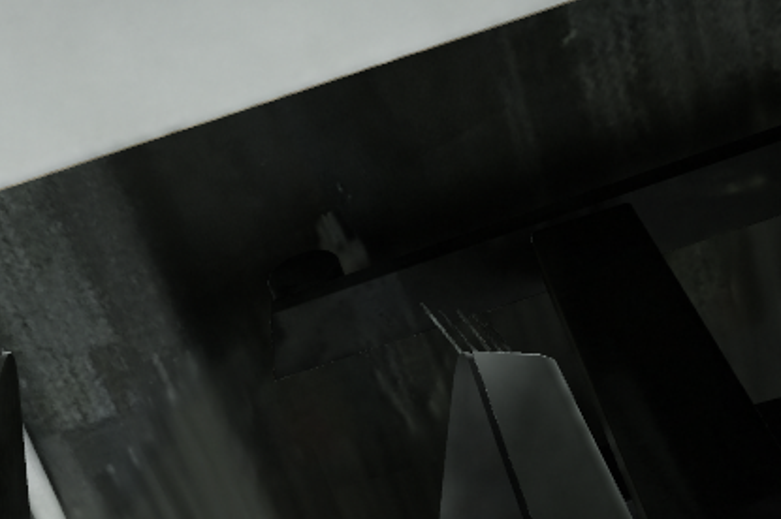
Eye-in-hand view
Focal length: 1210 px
I need the distance from the fingertips to the surface at (275, 15).
A. 38.3 cm
B. 84.1 cm
C. 7.9 cm
D. 17.4 cm
D
